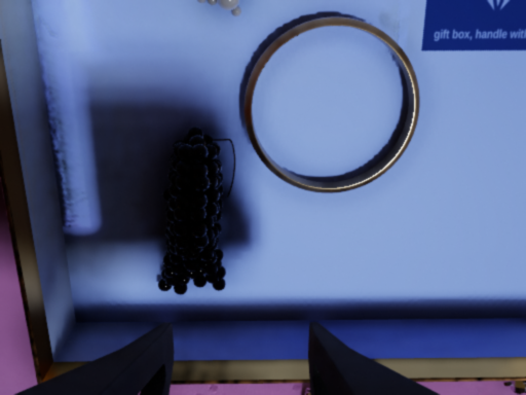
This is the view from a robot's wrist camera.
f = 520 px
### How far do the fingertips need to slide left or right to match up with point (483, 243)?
My estimate is 0.101 meters right.

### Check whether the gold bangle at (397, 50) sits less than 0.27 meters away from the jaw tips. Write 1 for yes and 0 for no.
1

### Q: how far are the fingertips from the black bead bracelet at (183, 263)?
0.052 meters, roughly.

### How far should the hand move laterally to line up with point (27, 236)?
0.075 meters left, approximately.

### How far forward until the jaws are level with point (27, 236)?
It's 0.019 meters.

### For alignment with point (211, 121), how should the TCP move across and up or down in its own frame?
It's 0.013 meters left and 0.063 meters up.

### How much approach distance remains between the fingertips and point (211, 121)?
Still 0.052 meters.

